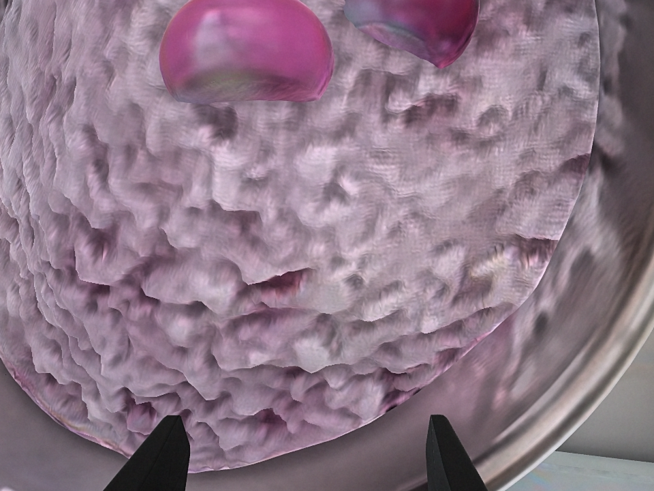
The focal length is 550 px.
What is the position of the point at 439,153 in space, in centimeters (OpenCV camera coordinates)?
(3.6, -3.0, 17.8)

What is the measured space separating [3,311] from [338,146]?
0.513 feet

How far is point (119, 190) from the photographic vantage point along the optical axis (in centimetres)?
16.1

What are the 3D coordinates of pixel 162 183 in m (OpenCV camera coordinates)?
(-0.048, -0.018, 0.163)

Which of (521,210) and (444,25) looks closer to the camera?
(444,25)

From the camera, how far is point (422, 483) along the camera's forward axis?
0.169m

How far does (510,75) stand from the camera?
0.185 m

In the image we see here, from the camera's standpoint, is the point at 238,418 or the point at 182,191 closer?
the point at 182,191

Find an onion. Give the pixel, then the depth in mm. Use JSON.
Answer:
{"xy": [220, 63], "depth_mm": 144}

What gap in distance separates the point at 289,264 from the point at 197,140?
44 mm

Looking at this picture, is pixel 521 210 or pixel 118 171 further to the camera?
pixel 521 210

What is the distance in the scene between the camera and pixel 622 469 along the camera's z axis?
23.7 cm

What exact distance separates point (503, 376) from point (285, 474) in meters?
0.086

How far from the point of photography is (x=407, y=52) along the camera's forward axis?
172mm

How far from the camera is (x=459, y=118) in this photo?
17.8cm

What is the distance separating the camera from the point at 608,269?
17.5 centimetres

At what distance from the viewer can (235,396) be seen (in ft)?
0.615

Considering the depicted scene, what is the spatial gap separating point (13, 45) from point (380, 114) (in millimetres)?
163
